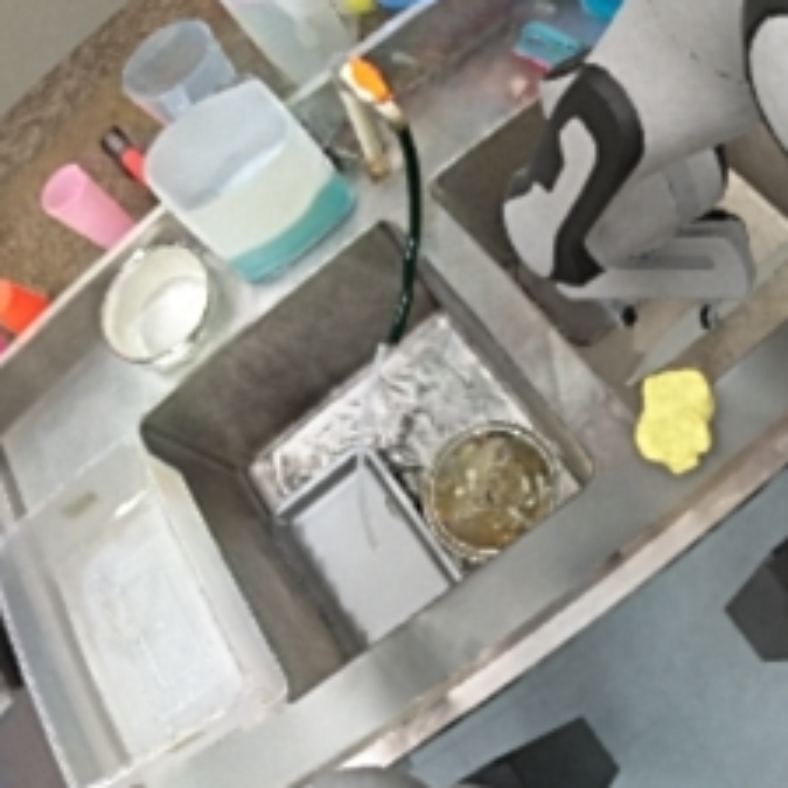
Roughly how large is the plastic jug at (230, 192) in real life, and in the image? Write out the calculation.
Actual size ≈ 17.9 cm
Edges: (189, 228), (304, 130)
Size in pixels = √((304 - 189)² + (228 - 130)²) = 151 px
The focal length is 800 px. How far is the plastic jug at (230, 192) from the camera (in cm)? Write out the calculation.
Distance = focal length × actual size / size in pixels = 800 × 17.9 / 151 = 94.8 cm
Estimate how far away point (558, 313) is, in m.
1.22
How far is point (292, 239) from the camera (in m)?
1.02
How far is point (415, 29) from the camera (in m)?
1.01
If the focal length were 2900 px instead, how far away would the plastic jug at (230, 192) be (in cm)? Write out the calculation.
Distance = focal length × actual size / size in pixels = 2900 × 17.9 / 151 = 343.8 cm
